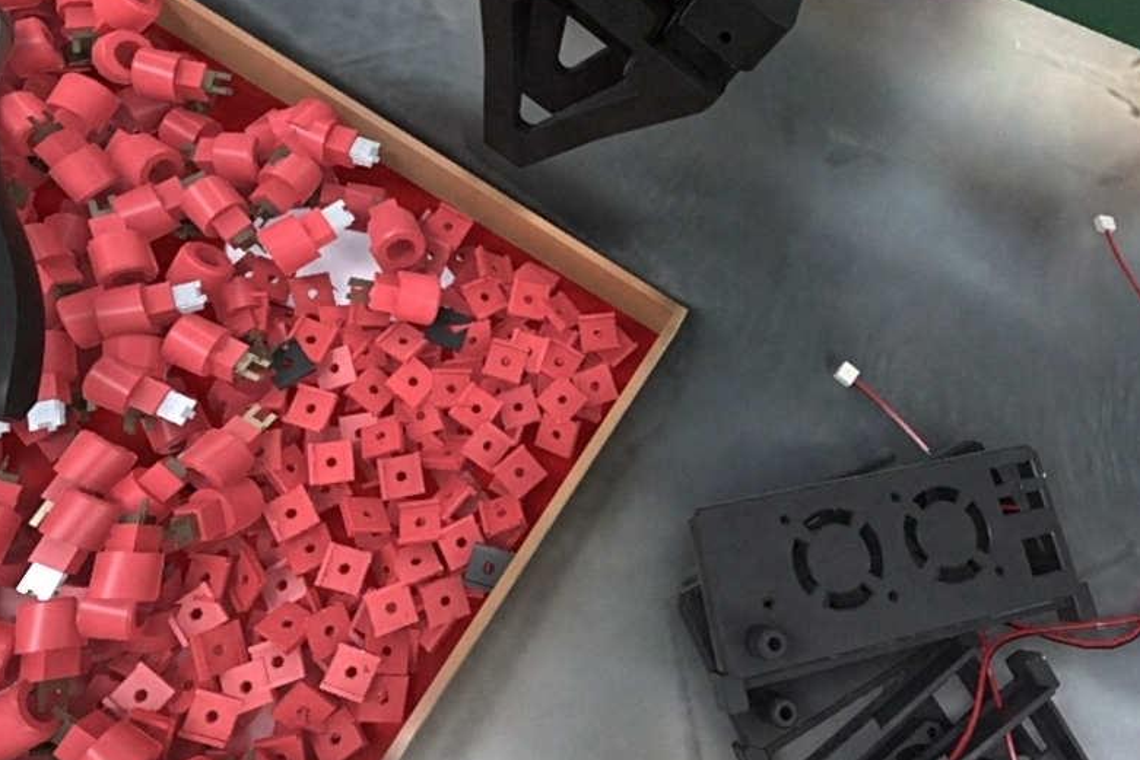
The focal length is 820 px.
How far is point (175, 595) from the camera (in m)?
0.253
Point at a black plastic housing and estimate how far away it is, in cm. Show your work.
Location: (988, 590)
Endpoints: (857, 475), (904, 649)
Apparent size = √((904 − 857)² + (649 − 475)²) = 180 px
Physical size ≈ 6.0 cm
Distance from the camera = focal length × physical size ÷ apparent size = 820 × 6.0 ÷ 180 = 27.3 cm
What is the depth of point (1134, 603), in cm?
33.1
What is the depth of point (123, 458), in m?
0.247
